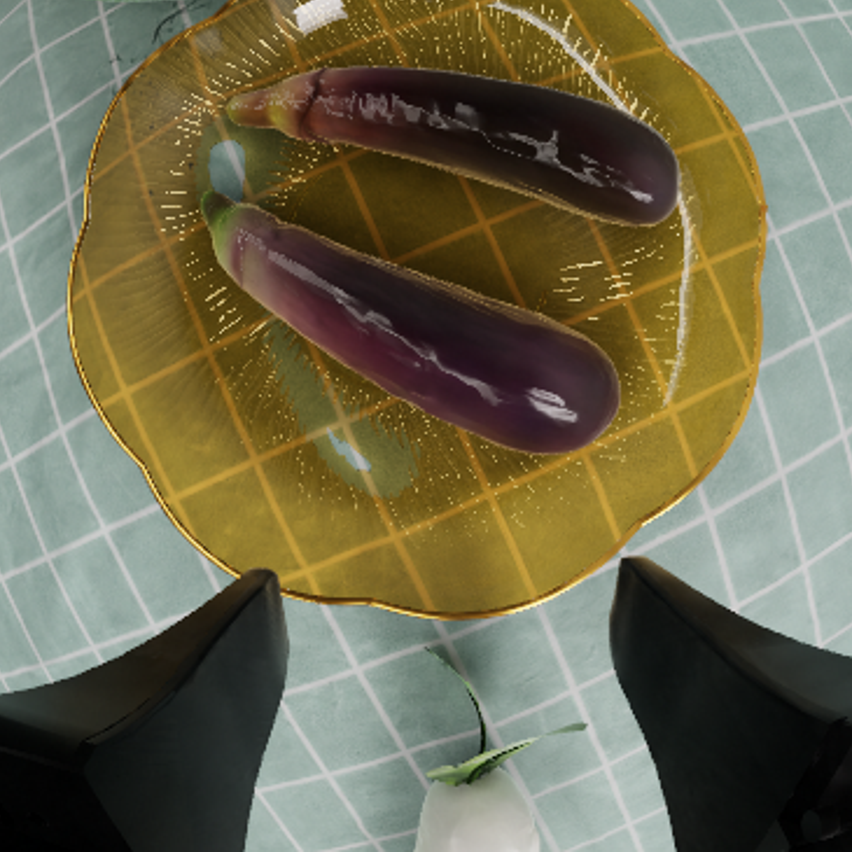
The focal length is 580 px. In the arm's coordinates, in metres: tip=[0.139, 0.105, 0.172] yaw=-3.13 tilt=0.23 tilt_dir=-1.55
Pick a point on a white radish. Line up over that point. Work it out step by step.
White radish: pixel (449, 818)
Going straight down, the gripper lands at: (446, 504)
Gap right in the image: about 0.000 m
Gap up in the image: about -0.117 m
Image right, in the arm's axes = (cos(yaw), sin(yaw)) = (cos(-3.13), sin(-3.13)) = (-1.000, -0.012)
Image up, in the arm's axes = (-sin(yaw), cos(yaw)) = (0.012, -1.000)
Move = gap right * image right + gap up * image up = 0.000 * (-1.000, -0.012) + (-0.117) * (0.012, -1.000) = (-0.001, 0.117) m
Target = tip + move = (0.139, 0.105) + (-0.001, 0.117) = (0.138, 0.222) m
Length of the move = sqrt((-0.001)^2 + 0.117^2) = 0.117 m
Lined up before the move (within 0.02 m)? 0.117 >= 0.02, so no
